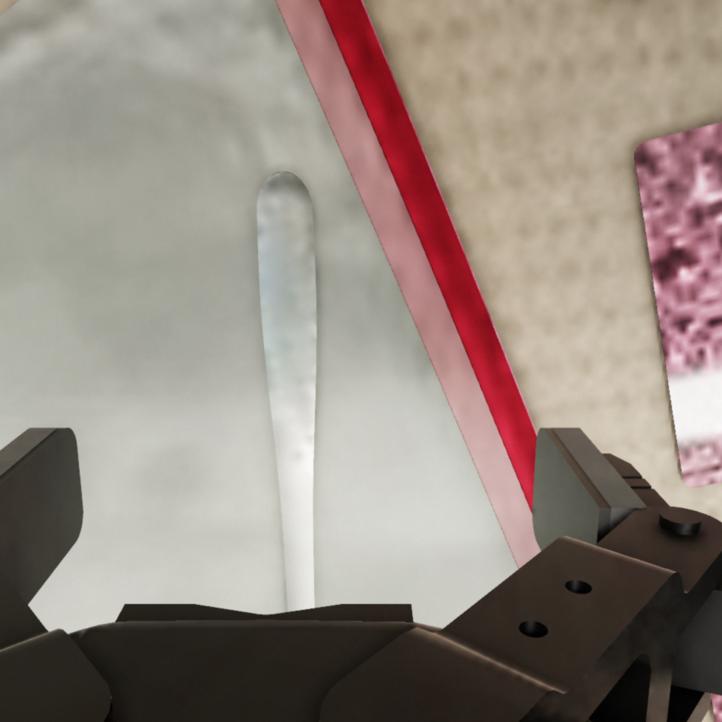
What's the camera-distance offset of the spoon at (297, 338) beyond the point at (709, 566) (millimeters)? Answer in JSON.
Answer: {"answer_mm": 92}
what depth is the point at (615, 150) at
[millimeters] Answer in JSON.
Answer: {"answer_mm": 173}
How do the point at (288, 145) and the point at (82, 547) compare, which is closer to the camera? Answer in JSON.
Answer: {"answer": "point at (288, 145)"}
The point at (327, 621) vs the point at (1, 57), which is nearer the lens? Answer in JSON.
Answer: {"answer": "point at (327, 621)"}
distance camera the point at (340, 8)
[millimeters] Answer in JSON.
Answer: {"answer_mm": 161}
